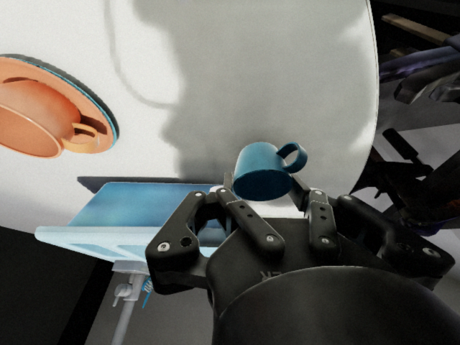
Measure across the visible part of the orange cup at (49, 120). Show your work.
Actual span ≈ 6.3 cm
Endpoints: (49, 86), (49, 158)
Span in pixels = 158 - 86 = 72 px
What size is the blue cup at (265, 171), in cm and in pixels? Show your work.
Actual span ≈ 5.6 cm
Endpoints: (235, 171), (298, 171)
Span in pixels = 298 - 235 = 63 px
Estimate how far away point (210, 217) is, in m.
0.120
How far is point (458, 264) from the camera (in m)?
0.821
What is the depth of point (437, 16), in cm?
42.4
